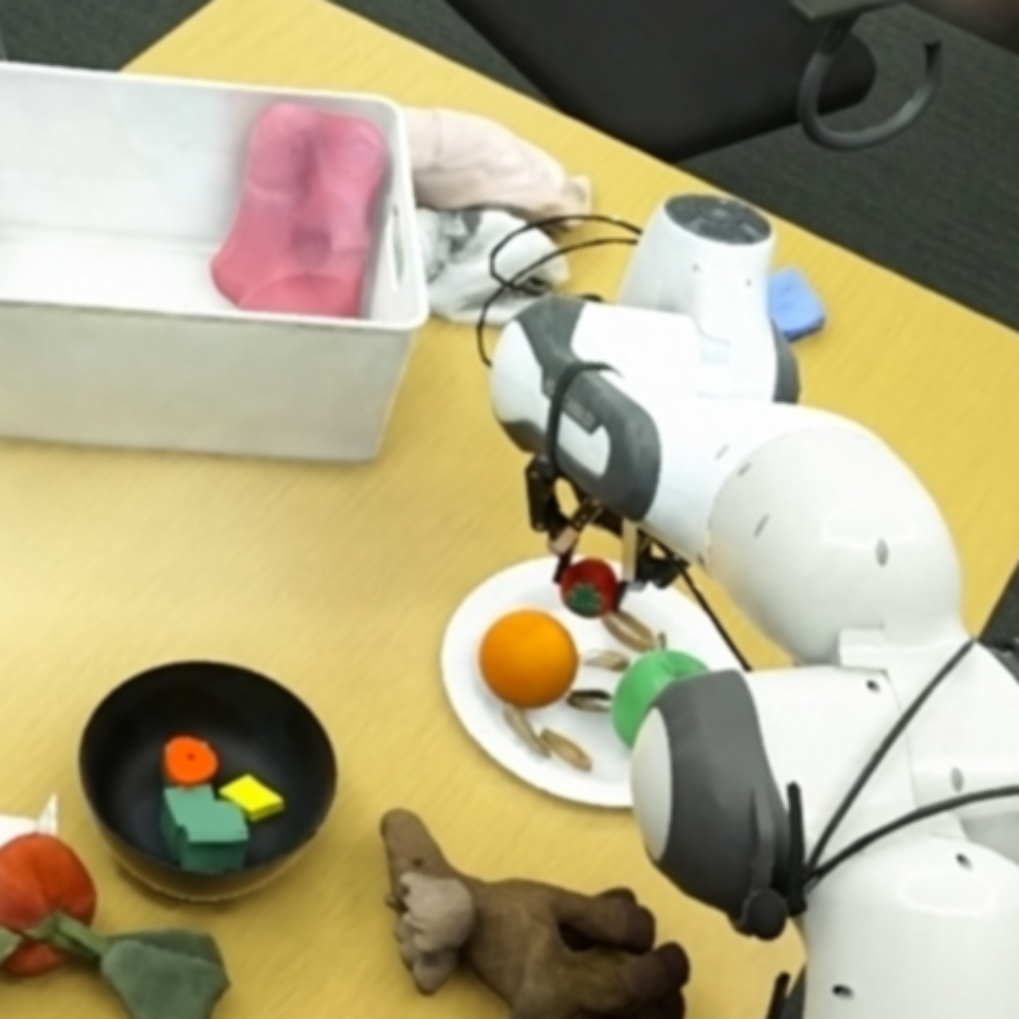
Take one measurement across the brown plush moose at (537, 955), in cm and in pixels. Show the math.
True size: about 20.3 cm
Edges: (385, 902), (686, 1007)
Size in pixels = sqrt((686 - 385)^2 + (1007 - 902)^2) = 319 px
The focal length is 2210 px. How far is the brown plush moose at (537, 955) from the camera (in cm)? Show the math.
Depth = focal length * true size / size in pixels = 2210 * 20.3 / 319 = 140.6 cm
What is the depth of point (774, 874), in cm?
95.5
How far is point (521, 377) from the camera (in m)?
1.318
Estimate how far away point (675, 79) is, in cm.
276.0
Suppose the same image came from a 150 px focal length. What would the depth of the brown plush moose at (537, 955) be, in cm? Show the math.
Depth = focal length * true size / size in pixels = 150 * 20.3 / 319 = 9.5 cm
